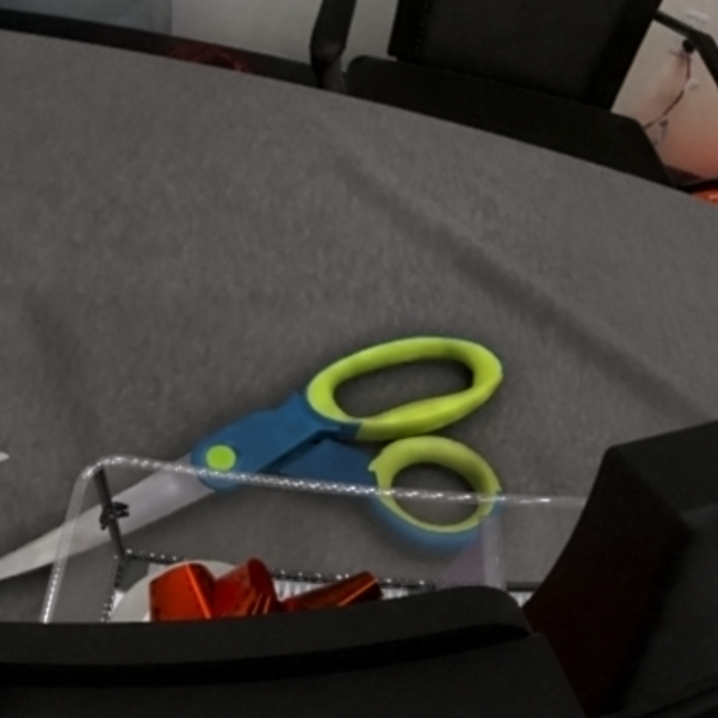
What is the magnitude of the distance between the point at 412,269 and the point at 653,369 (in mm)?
122

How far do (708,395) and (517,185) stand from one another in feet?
0.50

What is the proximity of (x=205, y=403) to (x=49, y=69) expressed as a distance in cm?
25.9

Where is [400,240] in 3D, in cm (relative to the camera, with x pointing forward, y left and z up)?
(32.5, -2.0, 5.5)

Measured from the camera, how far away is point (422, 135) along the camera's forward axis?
38.4 cm

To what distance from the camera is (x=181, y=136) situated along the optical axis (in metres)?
0.34

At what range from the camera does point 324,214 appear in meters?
0.33

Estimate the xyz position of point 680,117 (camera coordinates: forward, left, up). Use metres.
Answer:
(1.558, -0.836, 0.556)

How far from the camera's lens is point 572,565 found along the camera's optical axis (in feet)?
0.19

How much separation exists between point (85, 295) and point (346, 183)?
14.6 centimetres

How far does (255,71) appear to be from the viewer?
1.66 m

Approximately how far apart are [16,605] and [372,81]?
2.944 feet

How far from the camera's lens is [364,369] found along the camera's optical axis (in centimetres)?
26.5

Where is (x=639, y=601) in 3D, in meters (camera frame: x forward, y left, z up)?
(0.047, -0.021, -0.018)

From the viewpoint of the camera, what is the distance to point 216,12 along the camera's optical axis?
1.55 metres

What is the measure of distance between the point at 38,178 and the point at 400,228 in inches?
7.06

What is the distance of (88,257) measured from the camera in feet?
0.91

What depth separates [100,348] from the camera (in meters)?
0.25
